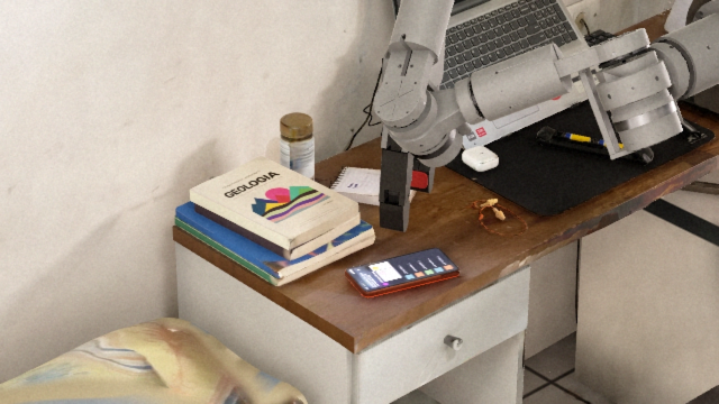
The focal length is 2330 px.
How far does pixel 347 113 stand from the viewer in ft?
13.445

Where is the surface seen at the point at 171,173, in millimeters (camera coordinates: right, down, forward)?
(-309, -47, 3825)

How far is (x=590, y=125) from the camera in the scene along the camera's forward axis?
4078 mm

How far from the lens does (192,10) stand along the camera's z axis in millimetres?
3723

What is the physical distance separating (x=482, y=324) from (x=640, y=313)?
0.867 metres

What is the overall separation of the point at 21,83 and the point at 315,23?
24.52 inches

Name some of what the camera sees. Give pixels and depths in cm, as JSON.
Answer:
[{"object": "paperback", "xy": [311, 245], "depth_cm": 365.9}, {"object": "phone", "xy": [380, 277], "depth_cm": 362.2}, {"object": "white earbud case", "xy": [488, 162], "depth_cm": 392.5}, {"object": "blue exercise book", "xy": [184, 210], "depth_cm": 377.5}]

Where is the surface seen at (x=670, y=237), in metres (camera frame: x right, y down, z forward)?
(0.583, 0.066, 4.370)

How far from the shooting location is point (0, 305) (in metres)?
3.657

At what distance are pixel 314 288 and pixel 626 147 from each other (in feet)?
2.115

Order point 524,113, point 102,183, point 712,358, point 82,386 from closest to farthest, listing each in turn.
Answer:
point 82,386, point 102,183, point 524,113, point 712,358

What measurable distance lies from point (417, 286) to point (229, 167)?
0.469 meters

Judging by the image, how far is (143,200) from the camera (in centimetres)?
380.1

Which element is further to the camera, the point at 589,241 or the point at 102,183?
the point at 589,241

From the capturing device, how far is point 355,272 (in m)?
3.636

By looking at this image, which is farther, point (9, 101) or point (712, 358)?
point (712, 358)

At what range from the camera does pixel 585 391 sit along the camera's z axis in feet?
15.392

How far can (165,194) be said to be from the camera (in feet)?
12.579
